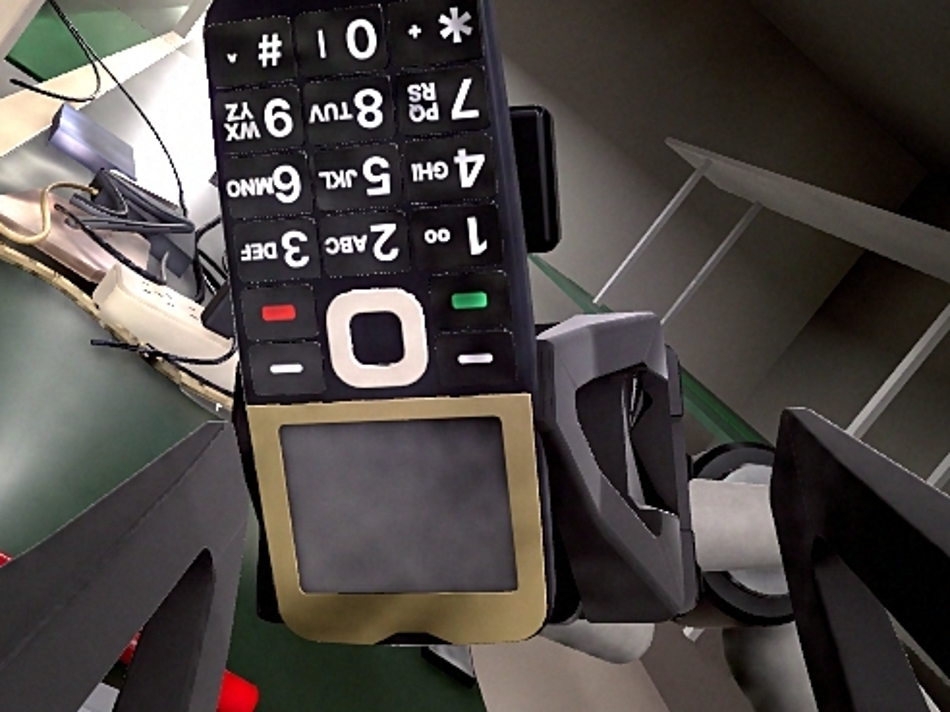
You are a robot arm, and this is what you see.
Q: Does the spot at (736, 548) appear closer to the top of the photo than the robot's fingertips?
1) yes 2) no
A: 2) no
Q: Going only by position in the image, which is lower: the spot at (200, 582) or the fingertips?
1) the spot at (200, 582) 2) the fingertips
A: 1) the spot at (200, 582)
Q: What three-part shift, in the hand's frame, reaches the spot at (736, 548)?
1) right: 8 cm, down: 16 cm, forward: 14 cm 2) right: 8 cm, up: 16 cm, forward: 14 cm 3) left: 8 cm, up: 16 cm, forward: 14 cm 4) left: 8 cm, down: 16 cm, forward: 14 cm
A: 1) right: 8 cm, down: 16 cm, forward: 14 cm
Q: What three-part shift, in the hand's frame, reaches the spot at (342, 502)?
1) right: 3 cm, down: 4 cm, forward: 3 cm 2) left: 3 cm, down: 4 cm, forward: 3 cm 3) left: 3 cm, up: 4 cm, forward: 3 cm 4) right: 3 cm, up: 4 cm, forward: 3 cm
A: 2) left: 3 cm, down: 4 cm, forward: 3 cm
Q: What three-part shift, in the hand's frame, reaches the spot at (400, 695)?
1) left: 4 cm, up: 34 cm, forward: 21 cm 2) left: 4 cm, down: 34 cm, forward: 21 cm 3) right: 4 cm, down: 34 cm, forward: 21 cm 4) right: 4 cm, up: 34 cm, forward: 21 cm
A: 2) left: 4 cm, down: 34 cm, forward: 21 cm
